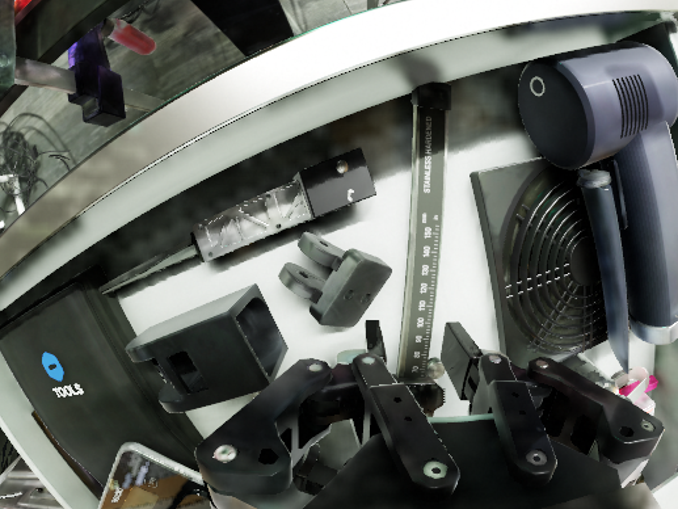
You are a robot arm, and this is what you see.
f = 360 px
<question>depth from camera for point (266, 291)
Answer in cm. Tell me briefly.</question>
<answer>Maybe 19.5 centimetres.</answer>
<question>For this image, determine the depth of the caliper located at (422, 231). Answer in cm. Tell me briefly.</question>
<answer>17.8 centimetres from the camera.</answer>
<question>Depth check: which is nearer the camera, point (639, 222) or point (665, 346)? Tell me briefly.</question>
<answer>Point (639, 222), by the look of it.</answer>
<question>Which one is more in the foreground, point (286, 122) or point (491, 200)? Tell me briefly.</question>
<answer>The closer one is point (286, 122).</answer>
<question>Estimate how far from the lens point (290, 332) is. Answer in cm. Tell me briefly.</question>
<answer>Roughly 20.0 centimetres from the viewpoint.</answer>
